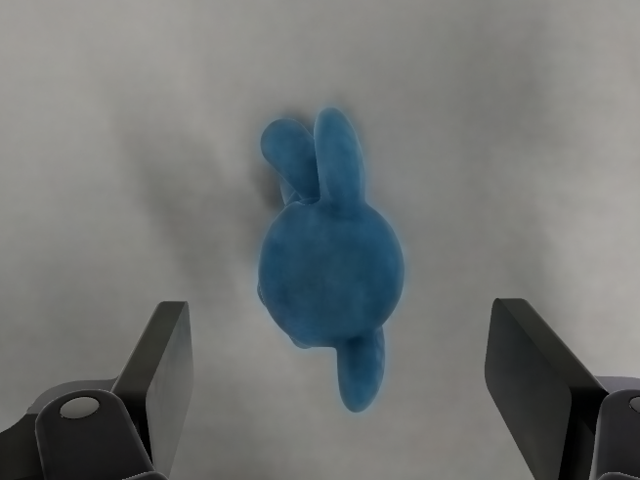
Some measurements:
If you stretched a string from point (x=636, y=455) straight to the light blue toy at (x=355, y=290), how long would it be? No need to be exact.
7 centimetres.
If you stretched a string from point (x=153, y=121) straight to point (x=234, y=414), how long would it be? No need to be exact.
12 centimetres.
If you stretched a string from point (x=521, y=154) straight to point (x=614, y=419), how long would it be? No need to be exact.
15 centimetres.
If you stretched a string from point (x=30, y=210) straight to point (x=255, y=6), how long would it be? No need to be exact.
11 centimetres.
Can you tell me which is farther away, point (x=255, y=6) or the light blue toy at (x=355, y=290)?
Point (x=255, y=6).
